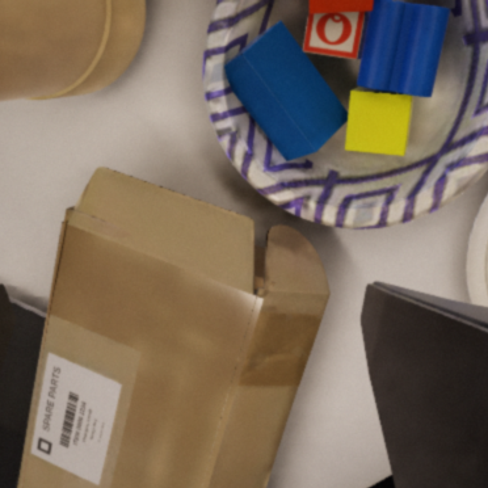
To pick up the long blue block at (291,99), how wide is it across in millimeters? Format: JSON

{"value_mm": 40}

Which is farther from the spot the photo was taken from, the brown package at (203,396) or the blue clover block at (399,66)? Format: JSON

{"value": "brown package"}

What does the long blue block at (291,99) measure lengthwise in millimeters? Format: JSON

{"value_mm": 60}

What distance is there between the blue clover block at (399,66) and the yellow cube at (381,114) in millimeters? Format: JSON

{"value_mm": 24}

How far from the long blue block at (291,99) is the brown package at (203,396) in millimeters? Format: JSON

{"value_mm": 169}

